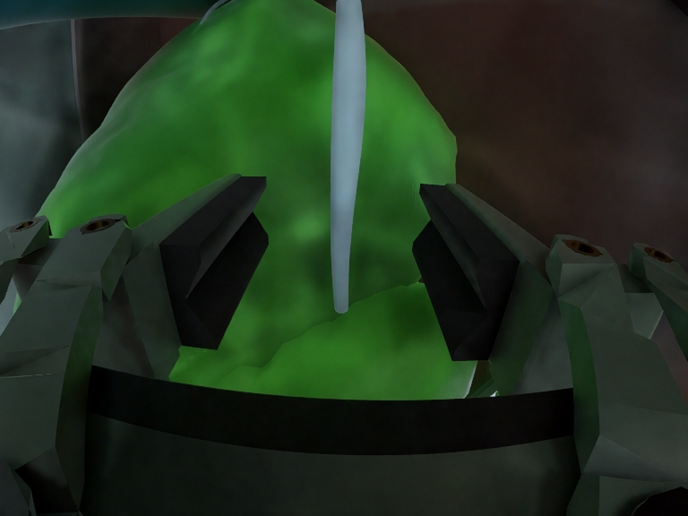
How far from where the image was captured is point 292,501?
0.055 feet

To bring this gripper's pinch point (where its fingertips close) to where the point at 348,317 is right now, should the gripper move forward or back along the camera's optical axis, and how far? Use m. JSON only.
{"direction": "forward", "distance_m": 0.033}

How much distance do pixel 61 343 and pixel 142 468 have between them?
0.039 feet

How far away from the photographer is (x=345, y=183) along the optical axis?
0.296 ft

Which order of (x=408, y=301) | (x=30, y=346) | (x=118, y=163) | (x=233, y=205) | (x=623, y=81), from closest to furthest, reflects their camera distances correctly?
(x=30, y=346), (x=233, y=205), (x=118, y=163), (x=408, y=301), (x=623, y=81)

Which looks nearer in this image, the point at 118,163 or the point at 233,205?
the point at 233,205

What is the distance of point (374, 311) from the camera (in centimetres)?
13.8

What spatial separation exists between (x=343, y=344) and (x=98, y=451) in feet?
0.361

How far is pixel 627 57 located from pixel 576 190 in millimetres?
111

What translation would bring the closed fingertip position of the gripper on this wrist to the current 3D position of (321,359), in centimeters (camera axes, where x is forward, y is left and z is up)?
(1.7, 0.7, -4.9)

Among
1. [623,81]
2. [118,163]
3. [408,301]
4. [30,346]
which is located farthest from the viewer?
[623,81]

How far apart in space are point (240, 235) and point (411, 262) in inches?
3.38

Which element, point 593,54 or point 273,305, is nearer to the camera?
point 273,305

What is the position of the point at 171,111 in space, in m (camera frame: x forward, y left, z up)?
(0.121, 0.070, 0.060)

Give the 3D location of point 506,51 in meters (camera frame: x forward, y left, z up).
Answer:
(0.196, -0.114, 0.145)

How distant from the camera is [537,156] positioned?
0.710 ft

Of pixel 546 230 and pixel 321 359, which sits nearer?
pixel 321 359

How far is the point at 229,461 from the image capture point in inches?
0.75

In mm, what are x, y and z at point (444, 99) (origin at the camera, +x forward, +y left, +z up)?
(228, -73, 115)

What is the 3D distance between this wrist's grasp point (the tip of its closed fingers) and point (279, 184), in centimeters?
2.9

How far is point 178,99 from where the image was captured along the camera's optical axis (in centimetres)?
12.3

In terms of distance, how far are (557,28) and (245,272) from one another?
0.255 meters

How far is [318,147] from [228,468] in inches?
4.70

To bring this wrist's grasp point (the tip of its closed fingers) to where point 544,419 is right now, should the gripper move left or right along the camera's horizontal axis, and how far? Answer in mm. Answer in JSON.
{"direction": "right", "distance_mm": 16}

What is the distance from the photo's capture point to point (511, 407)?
2.4 centimetres

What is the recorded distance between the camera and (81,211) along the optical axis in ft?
0.329

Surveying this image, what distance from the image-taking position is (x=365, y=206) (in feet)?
0.431
